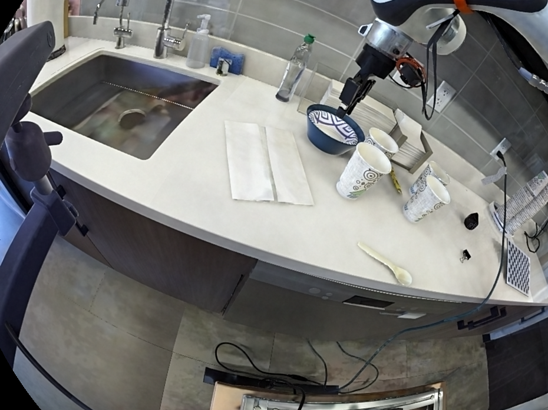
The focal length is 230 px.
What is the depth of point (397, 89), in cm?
70.7
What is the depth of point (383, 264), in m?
0.447
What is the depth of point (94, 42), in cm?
54.5
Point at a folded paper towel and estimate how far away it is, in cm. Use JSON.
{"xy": [274, 177], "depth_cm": 47.0}
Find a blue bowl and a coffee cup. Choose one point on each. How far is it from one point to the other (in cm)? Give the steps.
Blue bowl: pixel (331, 145), depth ≈ 56.1 cm
Coffee cup: pixel (354, 176), depth ≈ 47.3 cm
Difference in the image plane ≈ 9.0 cm
Depth difference = 56.1 − 47.3 = 8.8 cm
Total distance = √(difference in the image plane² + depth difference²) = √(9.0² + 8.8²) = 12.6 cm
